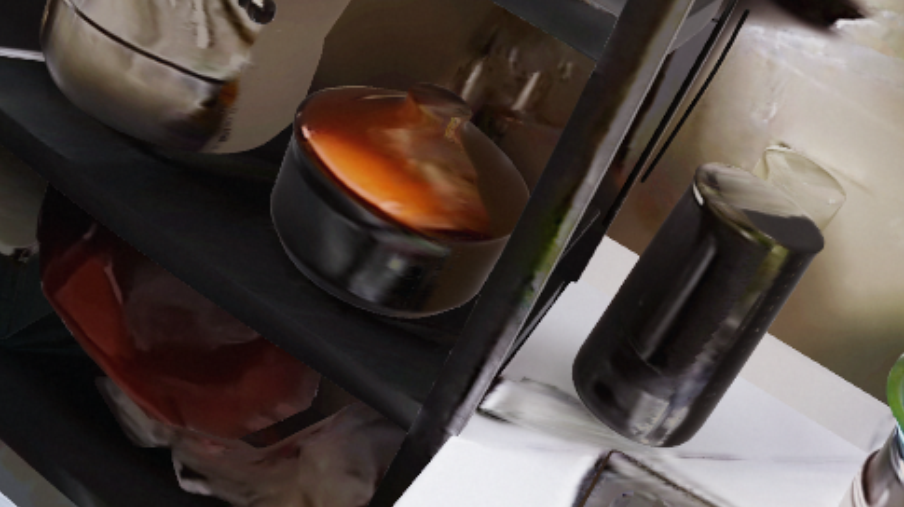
Tell me how wide the black kettle seen at column 630, row 353 is.

13.8 centimetres

Say how far the black kettle seen at column 630, row 353 is from the black casserole seen at column 429, row 209.

23.3 centimetres

From end to end, how long is the black kettle seen at column 630, row 353?

28.0 centimetres

